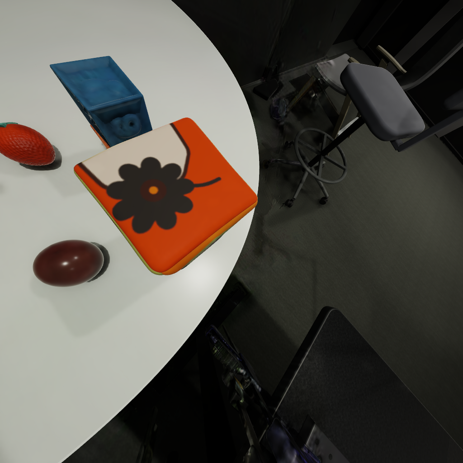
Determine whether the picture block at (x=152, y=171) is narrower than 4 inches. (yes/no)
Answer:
Yes
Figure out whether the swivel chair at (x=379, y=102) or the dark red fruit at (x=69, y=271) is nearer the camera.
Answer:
The dark red fruit
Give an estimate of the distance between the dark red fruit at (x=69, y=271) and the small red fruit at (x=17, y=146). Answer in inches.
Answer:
6.5 inches
